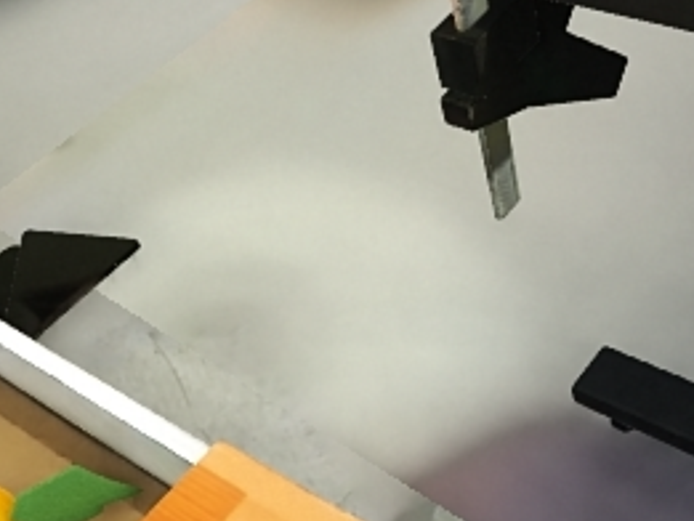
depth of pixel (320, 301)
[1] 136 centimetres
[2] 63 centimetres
1

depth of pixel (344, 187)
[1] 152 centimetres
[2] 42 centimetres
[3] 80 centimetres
1

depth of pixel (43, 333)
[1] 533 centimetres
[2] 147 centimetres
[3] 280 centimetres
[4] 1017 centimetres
2

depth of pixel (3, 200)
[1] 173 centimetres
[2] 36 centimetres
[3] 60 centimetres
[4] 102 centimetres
1

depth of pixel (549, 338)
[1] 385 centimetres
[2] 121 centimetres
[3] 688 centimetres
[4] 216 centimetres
2

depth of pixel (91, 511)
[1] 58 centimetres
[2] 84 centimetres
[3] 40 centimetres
1

